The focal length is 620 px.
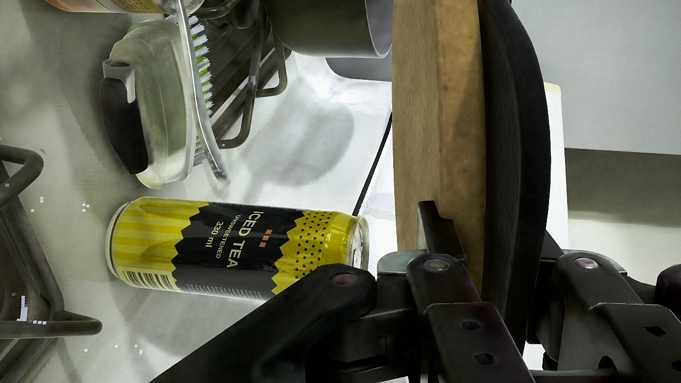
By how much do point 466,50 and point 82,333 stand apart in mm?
233

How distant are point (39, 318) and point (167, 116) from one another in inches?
5.21

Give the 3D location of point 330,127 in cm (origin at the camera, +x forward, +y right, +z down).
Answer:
(64.2, -1.0, -6.6)

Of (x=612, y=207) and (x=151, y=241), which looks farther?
(x=612, y=207)

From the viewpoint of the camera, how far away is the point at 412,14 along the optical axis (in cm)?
20.5

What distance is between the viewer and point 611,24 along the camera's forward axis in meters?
0.655

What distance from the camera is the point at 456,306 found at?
0.100m

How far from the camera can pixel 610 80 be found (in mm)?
687

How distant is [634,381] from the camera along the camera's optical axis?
3.40 inches

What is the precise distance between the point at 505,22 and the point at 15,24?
0.245 metres

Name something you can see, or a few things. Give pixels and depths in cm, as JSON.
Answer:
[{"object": "yellow black drink can", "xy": [144, 258], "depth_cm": 35.8}, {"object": "grate", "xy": [230, 144], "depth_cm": 46.7}, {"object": "metal spoon", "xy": [207, 141], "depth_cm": 27.5}]

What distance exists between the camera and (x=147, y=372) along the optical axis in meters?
0.383

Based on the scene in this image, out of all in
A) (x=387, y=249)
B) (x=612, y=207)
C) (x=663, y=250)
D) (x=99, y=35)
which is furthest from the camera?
(x=612, y=207)

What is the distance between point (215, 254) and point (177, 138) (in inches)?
3.34

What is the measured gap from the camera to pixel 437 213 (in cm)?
15.6

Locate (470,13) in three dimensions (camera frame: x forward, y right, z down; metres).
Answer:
(0.152, 0.032, -0.044)

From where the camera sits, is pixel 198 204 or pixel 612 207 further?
pixel 612 207

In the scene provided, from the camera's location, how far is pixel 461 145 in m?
0.149
